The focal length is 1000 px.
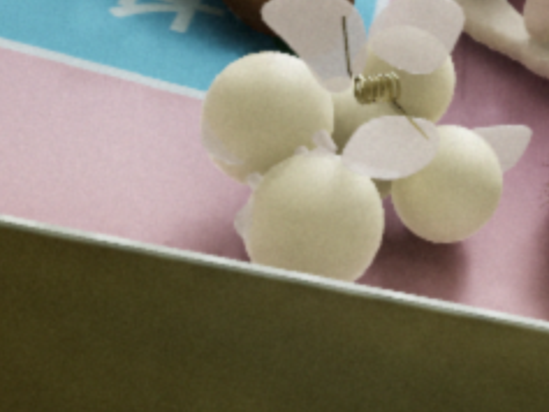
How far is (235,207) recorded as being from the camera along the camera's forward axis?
161 millimetres

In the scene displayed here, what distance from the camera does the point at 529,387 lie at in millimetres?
104

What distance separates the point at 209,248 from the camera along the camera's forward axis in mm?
153

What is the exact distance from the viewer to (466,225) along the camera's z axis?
0.15 m

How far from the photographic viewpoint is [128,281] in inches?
3.99

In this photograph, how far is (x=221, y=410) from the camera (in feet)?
0.36

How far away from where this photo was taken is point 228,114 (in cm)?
14.3

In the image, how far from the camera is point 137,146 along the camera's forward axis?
0.17 meters
